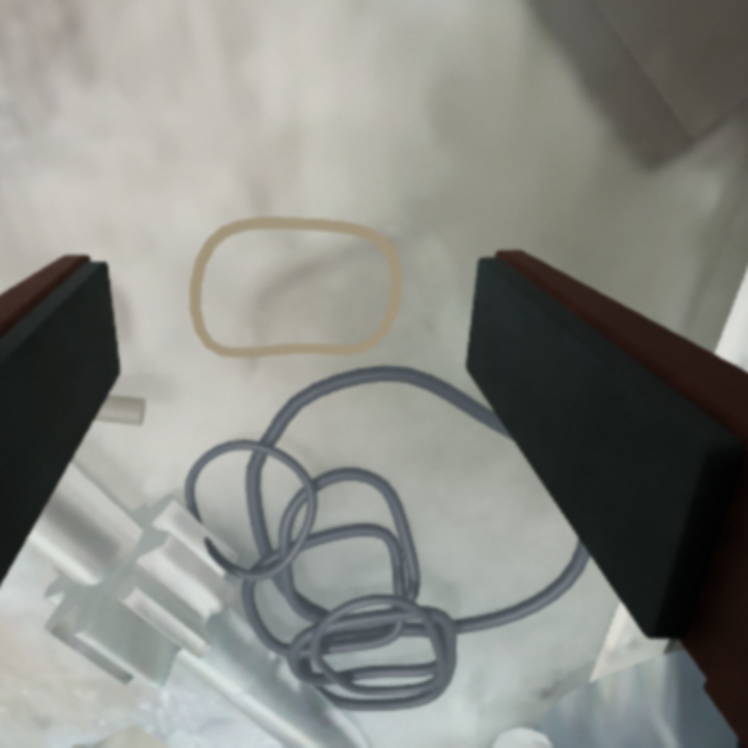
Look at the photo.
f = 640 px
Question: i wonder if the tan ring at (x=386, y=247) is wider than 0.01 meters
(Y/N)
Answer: Y.

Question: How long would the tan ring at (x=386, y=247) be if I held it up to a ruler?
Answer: ~0.044 meters.

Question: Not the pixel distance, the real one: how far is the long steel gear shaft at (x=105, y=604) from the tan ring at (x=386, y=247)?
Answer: ~0.096 meters.

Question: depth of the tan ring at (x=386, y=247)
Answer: ~0.128 meters.

